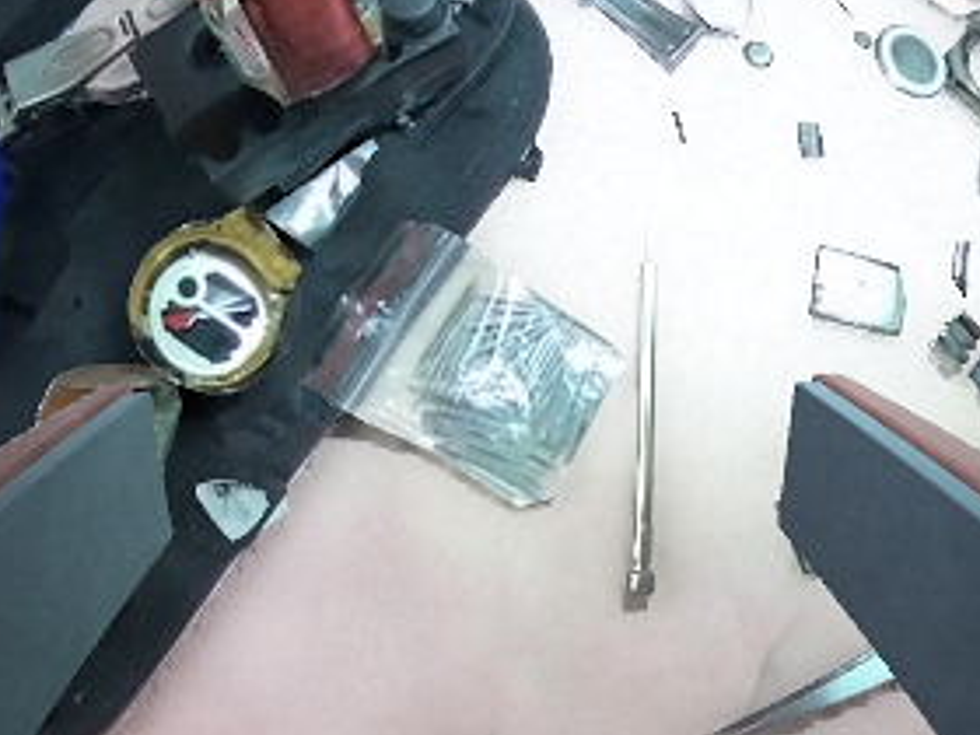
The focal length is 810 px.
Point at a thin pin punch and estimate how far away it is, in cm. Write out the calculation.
Location: (649, 278)
Opposite edges: (640, 594), (645, 245)
Apparent size = √((645 − 640)² + (594 − 245)²) = 349 px
Real size ≈ 8.1 cm
Distance = focal length × real size / apparent size = 810 × 8.1 / 349 = 18.8 cm
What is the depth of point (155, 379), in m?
0.169
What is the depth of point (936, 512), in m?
0.062
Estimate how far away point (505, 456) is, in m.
0.183
